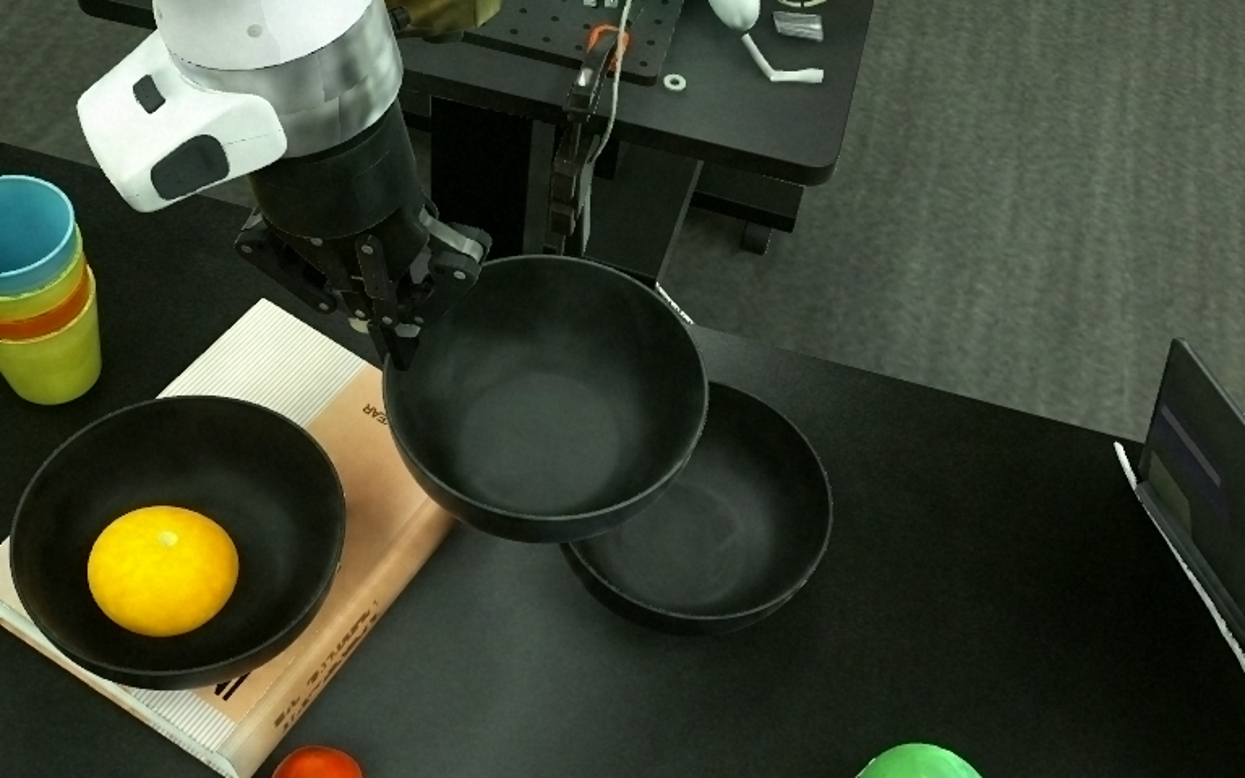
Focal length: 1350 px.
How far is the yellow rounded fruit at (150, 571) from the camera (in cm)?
67.1
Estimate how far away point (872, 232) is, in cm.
205.6
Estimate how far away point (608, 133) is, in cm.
99.8
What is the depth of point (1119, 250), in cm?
209.6
